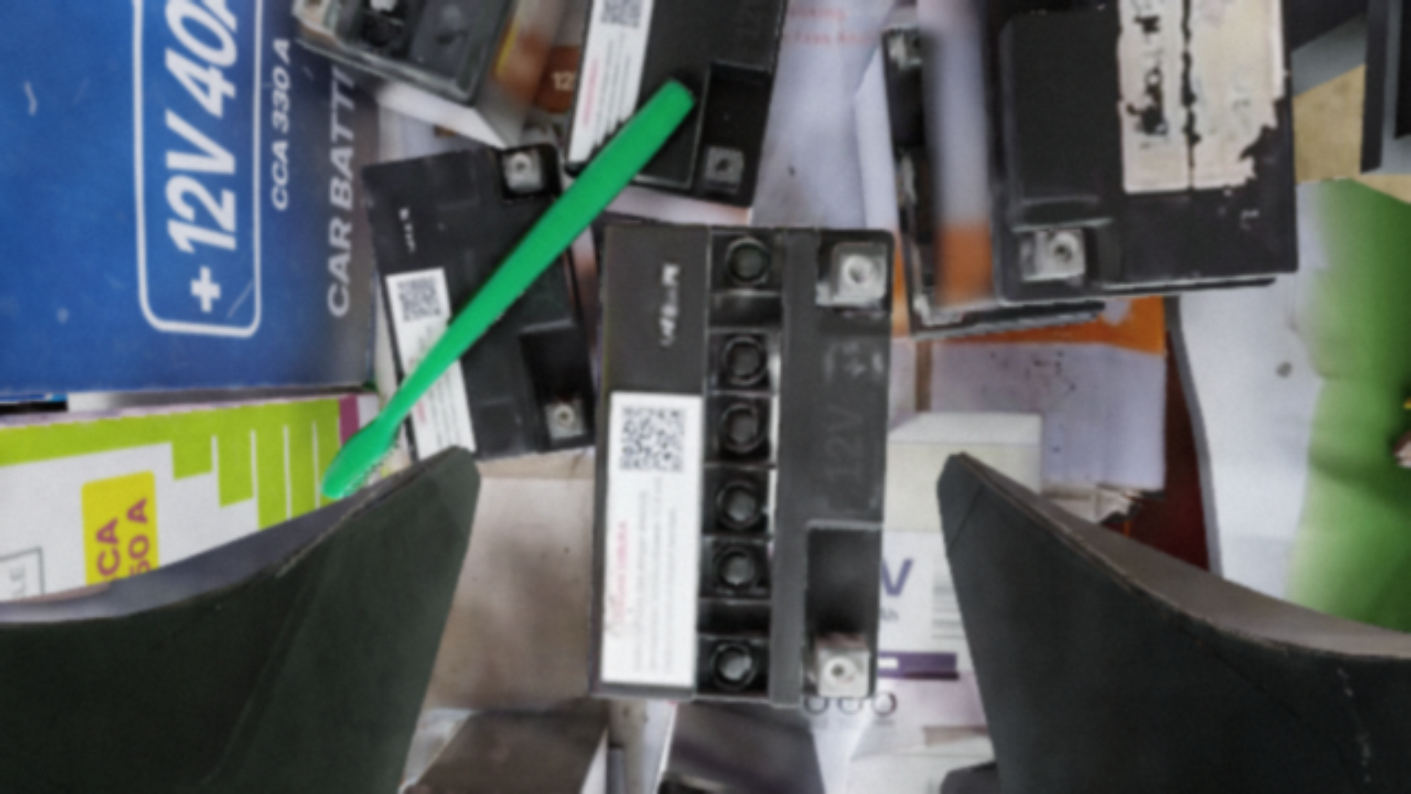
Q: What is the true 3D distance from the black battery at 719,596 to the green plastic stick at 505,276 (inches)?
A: 5.9 inches
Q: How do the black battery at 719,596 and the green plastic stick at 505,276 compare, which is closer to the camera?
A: the black battery
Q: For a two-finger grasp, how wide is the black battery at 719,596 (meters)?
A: 0.066 meters
